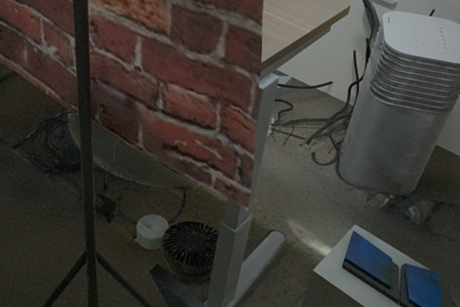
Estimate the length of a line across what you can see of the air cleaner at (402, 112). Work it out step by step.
Actual span ≈ 65.2 cm
Edges: (379, 190), (432, 17)
Span in pixels = √((432 - 379)² + (190 - 17)²) = 181 px
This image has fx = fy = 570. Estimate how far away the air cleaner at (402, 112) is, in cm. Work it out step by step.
Depth = focal length × actual span / span in pixels = 570 × 65.2 / 181 = 205.3 cm
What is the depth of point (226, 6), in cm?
74.6
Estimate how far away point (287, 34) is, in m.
1.251
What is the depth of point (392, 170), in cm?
210.3
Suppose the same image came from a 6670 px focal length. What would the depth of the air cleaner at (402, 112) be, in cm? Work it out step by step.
Depth = focal length × actual span / span in pixels = 6670 × 65.2 / 181 = 2402.7 cm
